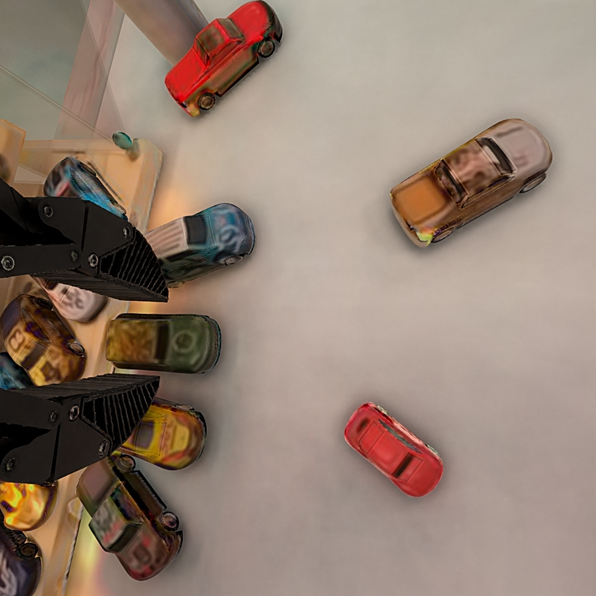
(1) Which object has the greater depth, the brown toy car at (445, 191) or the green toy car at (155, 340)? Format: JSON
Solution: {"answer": "green toy car"}
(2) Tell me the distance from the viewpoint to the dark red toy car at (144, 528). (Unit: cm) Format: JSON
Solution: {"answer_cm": 17.9}
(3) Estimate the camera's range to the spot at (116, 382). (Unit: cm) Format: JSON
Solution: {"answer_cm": 15.8}
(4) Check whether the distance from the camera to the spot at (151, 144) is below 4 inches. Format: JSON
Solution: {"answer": false}
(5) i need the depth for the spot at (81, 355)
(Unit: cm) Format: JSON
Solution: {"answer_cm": 20.5}
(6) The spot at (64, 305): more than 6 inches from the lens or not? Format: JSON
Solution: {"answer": true}
